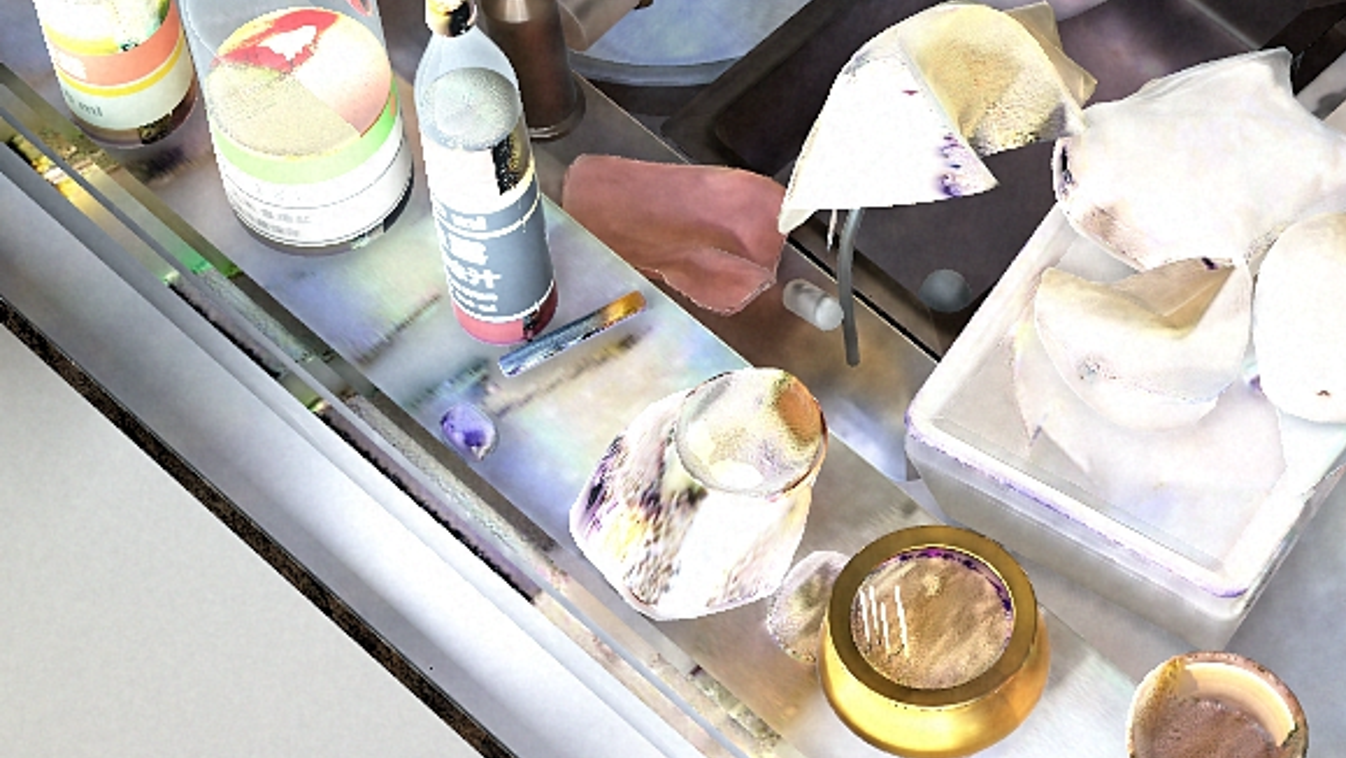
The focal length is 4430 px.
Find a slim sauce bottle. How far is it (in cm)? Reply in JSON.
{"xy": [482, 140], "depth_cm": 219.8}
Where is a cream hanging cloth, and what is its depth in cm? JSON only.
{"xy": [935, 133], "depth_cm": 229.4}
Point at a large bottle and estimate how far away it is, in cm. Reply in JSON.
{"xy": [294, 77], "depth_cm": 225.0}
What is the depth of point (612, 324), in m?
2.352
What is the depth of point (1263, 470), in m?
2.323
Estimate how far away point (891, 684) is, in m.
2.162
